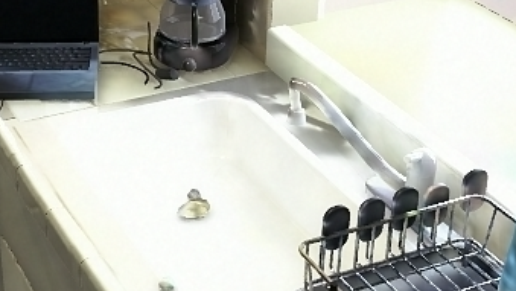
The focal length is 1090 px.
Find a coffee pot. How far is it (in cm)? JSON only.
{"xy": [206, 19], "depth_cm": 220.7}
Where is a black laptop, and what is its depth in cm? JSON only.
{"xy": [46, 31], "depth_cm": 230.5}
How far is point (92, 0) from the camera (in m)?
2.299
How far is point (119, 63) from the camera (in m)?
2.262
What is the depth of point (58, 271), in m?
1.836
